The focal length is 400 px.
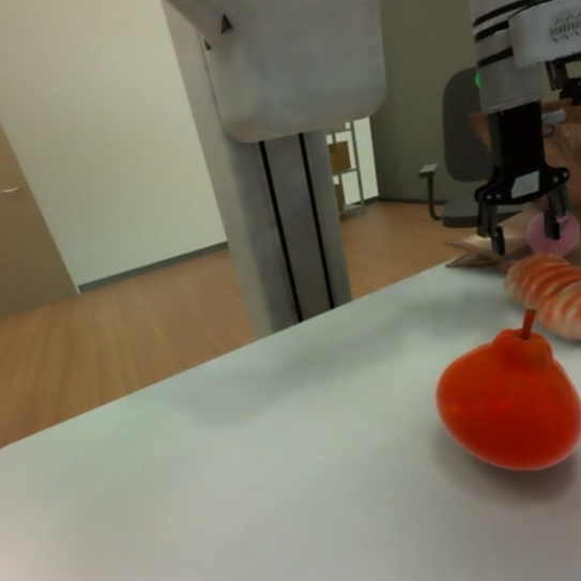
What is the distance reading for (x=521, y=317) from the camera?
417 mm

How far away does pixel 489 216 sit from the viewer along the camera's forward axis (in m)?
0.437

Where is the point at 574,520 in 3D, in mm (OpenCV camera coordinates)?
(157, 128, 207)

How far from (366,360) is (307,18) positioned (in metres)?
0.404

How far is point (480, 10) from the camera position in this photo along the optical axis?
36.9cm

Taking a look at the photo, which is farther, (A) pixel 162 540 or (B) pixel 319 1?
(B) pixel 319 1

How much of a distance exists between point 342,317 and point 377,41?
14.38 inches

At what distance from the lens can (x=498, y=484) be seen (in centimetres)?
23.9

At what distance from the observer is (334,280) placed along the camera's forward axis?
2.648ft

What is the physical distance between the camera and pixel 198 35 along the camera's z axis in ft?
2.003

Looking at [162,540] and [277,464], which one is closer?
[162,540]

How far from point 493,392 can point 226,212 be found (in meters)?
0.636

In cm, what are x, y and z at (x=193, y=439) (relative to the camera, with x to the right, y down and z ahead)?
(-8.5, 13.1, 34.6)

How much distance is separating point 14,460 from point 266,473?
0.836 ft

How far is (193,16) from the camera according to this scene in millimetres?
493

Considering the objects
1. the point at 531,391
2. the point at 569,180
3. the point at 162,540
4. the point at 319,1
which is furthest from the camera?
the point at 569,180

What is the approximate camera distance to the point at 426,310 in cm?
47.9
